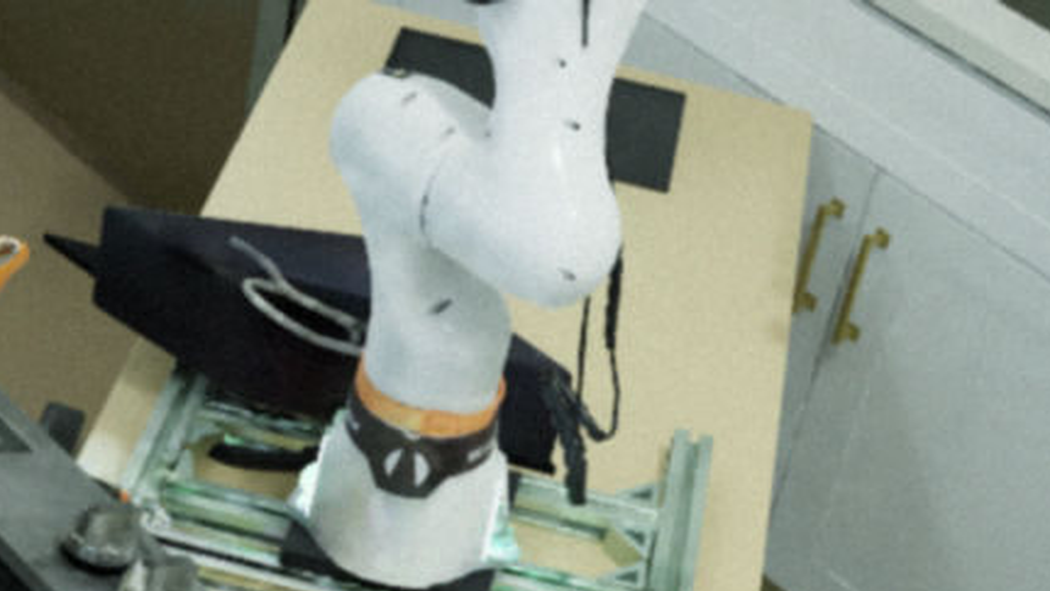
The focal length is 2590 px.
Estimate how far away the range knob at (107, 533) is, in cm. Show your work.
Real size ~ 5.1 cm
Endpoints: (63, 533), (134, 533)
Size in the image = 134 - 63 = 71 px
Depth = focal length * real size / size in the image = 2590 * 5.1 / 71 = 186.0 cm
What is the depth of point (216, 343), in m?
2.27
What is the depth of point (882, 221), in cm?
295.1
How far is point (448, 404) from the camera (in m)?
2.00
